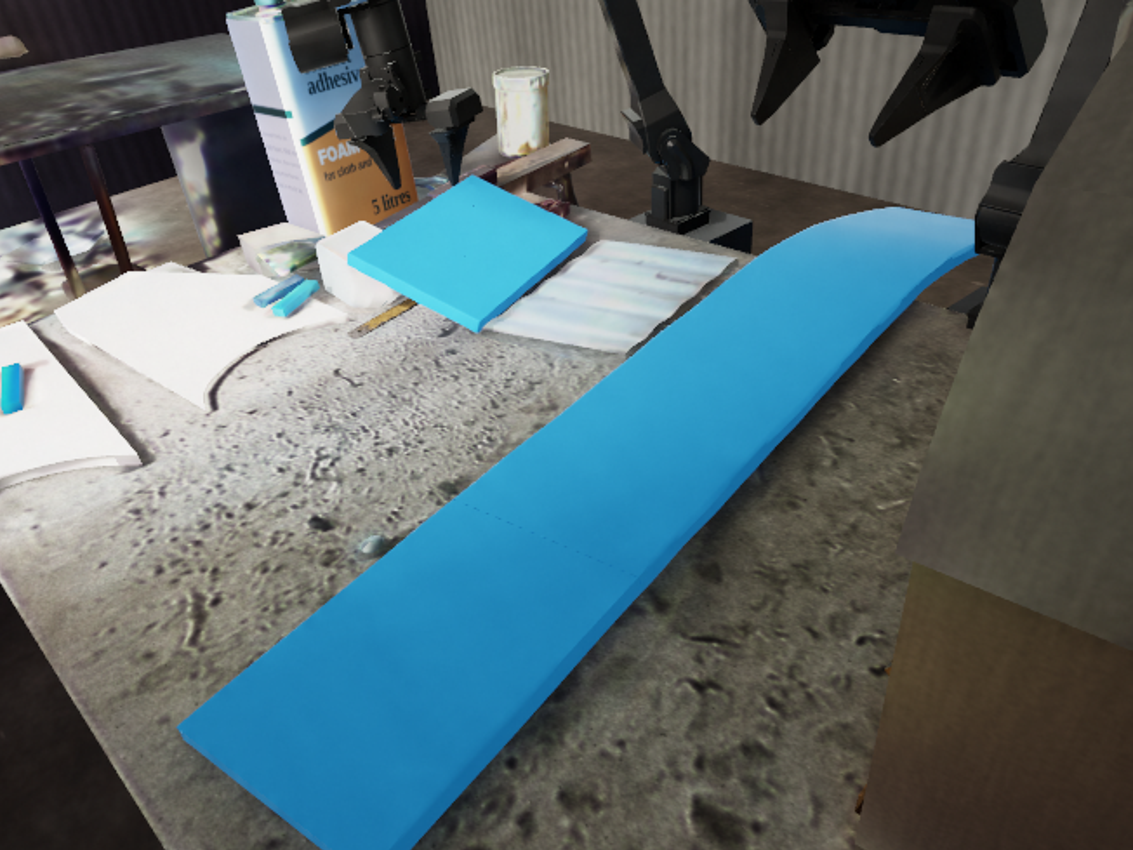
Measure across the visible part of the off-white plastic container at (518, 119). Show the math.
Real size ~ 8.2 cm
Opposite edges: (497, 121), (548, 118)
Apparent size = sqrt((548 - 497)**2 + (121 - 118)**2) = 51 px
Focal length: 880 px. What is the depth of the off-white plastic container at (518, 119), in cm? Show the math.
Depth = focal length * real size / apparent size = 880 * 8.2 / 51 = 141.5 cm
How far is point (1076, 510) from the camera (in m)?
0.280
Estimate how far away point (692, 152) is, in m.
1.087
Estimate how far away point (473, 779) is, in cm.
53.1
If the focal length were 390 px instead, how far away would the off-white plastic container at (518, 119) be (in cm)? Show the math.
Depth = focal length * real size / apparent size = 390 * 8.2 / 51 = 62.7 cm
